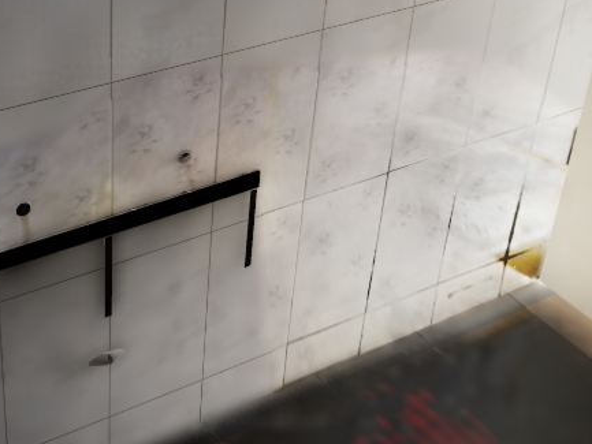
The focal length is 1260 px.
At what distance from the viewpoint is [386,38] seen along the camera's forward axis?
11.627 ft

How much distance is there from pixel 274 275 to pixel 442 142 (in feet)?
2.228

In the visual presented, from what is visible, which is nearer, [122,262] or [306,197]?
[122,262]

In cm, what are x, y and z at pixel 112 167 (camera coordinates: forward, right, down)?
(318.2, -46.3, -13.8)

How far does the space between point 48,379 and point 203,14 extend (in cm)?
109.6

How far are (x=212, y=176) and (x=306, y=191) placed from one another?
371 mm

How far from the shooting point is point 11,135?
115.99 inches

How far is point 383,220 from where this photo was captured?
13.022 ft

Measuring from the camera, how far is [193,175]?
336.7cm

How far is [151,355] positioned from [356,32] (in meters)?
1.093

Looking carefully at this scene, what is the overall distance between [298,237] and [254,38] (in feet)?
2.421

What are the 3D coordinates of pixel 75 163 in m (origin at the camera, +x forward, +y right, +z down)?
(3.104, -0.543, -0.145)

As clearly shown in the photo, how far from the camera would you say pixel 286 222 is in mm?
3693

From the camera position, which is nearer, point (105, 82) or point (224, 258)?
point (105, 82)

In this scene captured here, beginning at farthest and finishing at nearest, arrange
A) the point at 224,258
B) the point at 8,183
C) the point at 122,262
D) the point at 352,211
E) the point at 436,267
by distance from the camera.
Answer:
the point at 436,267 > the point at 352,211 > the point at 224,258 > the point at 122,262 > the point at 8,183

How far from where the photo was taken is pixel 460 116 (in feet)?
12.893

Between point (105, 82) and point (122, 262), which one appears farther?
point (122, 262)

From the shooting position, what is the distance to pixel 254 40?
3.249 m

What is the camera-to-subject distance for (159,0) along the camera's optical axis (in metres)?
3.000

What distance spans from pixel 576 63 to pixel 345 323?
3.726ft

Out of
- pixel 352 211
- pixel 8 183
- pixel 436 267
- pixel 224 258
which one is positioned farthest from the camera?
pixel 436 267

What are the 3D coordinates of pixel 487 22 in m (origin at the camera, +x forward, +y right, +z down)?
(3.773, 0.569, -0.593)

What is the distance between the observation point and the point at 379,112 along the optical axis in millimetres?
3689
